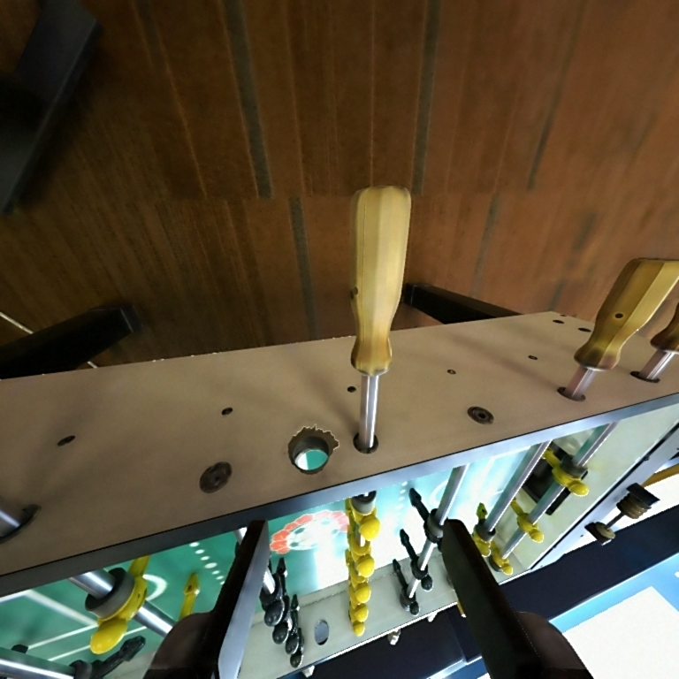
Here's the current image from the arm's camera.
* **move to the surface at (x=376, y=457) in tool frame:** 3 centimetres right, 5 centimetres down and 10 centimetres forward
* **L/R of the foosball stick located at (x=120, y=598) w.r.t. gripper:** left
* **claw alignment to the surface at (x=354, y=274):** 0 centimetres right and 12 centimetres up
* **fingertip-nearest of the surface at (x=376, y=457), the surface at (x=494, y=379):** the surface at (x=376, y=457)
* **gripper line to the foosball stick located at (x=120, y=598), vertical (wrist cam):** 22 centimetres down
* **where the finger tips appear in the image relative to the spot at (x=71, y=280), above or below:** below
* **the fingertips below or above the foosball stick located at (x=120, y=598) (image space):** above
